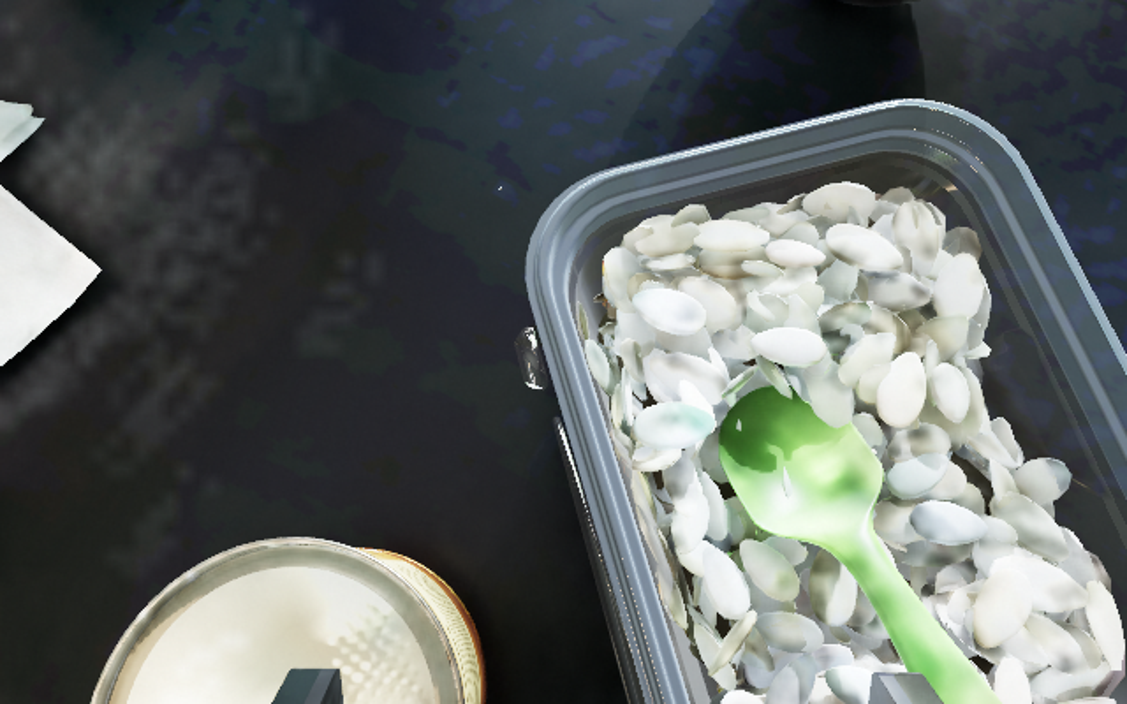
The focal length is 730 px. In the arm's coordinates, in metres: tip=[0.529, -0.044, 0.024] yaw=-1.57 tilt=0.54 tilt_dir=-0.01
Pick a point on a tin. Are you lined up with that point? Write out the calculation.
Tin: at (423, 616)
Where the gripper would land: (581, 624)
Error right in the image ~ -0.040 m
Error up in the image ~ 0.005 m
Image right, in the arm's axes = (cos(yaw), sin(yaw)) = (cos(-1.57), sin(-1.57)) = (0.001, -1.000)
Image up, in the arm's axes = (-sin(yaw), cos(yaw)) = (1.000, 0.001)
Move = error right * image right + error up * image up = -0.040 * (0.001, -1.000) + 0.005 * (1.000, 0.001) = (0.005, 0.040) m
New position = tip + move = (0.529, -0.044) + (0.005, 0.040) = (0.534, -0.004) m
Length of the move = sqrt(0.005**2 + 0.040**2) = 0.040 m
Lined up (within 0.02 m)? 0.040 >= 0.02, so no
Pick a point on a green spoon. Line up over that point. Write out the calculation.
Green spoon: at (816, 470)
Where the gripper would land: (581, 624)
Error right in the image ~ 0.065 m
Error up in the image ~ 0.043 m
Image right, in the arm's axes = (cos(yaw), sin(yaw)) = (cos(-1.57), sin(-1.57)) = (0.001, -1.000)
Image up, in the arm's axes = (-sin(yaw), cos(yaw)) = (1.000, 0.001)
Move = error right * image right + error up * image up = 0.065 * (0.001, -1.000) + 0.043 * (1.000, 0.001) = (0.043, -0.065) m
New position = tip + move = (0.529, -0.044) + (0.043, -0.065) = (0.572, -0.109) m
Length of the move = sqrt(0.043**2 + (-0.065)**2) = 0.078 m
Lined up before moving (within 0.02 m)? 0.078 >= 0.02, so no
